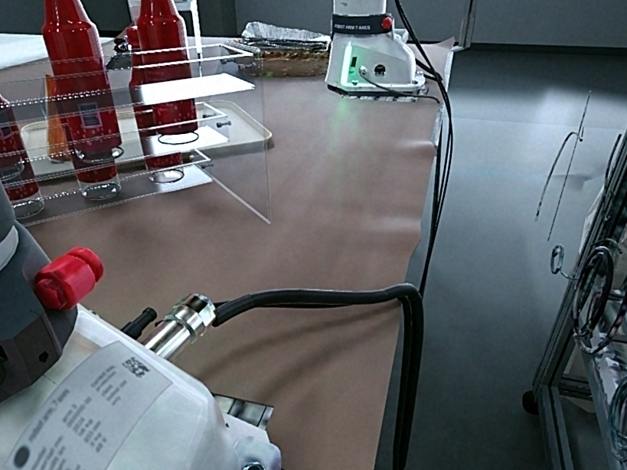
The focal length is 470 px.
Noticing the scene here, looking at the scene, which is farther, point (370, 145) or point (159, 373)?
point (370, 145)

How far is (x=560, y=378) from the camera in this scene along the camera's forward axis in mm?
1114

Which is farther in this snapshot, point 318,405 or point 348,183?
point 348,183

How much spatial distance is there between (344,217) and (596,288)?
54.6cm

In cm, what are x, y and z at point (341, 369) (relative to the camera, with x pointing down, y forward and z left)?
(10.2, 35.2, -2.1)

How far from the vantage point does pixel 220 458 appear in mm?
219

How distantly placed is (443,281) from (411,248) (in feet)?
4.323

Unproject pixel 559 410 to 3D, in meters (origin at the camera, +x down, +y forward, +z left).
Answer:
(0.404, 1.066, -0.563)

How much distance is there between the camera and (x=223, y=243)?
20.40 inches

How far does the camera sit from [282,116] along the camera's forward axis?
94.1cm

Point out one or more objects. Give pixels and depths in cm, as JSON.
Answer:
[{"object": "red bottle", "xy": [160, 8], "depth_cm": 49.3}, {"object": "clear rack", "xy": [236, 72], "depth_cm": 46.7}, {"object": "cable", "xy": [396, 446], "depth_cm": 51.3}]

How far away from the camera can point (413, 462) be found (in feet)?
3.579

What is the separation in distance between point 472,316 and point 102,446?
1541mm

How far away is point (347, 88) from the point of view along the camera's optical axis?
3.488ft

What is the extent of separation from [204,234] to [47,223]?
193 millimetres

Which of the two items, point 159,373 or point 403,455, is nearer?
point 159,373

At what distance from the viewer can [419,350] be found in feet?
1.493

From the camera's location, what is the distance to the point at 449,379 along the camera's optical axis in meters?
1.327
